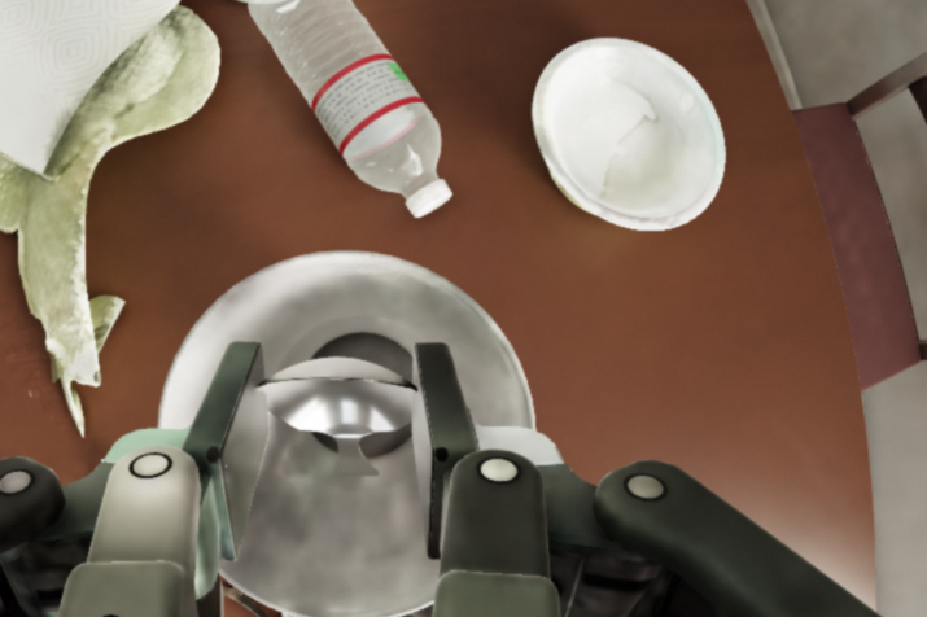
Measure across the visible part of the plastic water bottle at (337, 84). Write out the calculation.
Real size ~ 6.2 cm
Endpoints: (308, 104), (388, 51)
Size in pixels = sqrt((388 - 308)**2 + (104 - 51)**2) = 96 px
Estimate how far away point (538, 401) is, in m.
0.41
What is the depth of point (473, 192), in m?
0.43
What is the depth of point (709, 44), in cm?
44.6
